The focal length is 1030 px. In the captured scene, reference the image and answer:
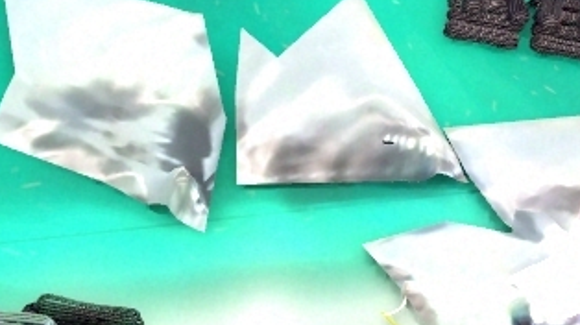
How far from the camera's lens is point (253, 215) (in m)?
1.29

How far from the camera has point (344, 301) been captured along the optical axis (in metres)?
1.20

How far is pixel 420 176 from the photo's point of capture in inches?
53.30

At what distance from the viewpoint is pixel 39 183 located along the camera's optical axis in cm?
128.4

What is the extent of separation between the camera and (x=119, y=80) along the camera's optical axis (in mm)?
1426

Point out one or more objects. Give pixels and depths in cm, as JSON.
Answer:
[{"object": "flat bag", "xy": [516, 318], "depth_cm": 116.4}]

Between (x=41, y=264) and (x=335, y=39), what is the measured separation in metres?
0.53

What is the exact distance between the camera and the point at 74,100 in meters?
1.39

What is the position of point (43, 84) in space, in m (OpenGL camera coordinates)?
(-0.342, 0.109, -1.395)

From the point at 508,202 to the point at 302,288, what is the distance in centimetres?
30.2

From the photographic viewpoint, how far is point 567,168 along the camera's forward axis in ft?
4.37

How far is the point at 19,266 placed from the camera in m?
1.18

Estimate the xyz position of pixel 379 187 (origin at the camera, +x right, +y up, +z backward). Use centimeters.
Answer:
(11.3, -3.1, -134.9)
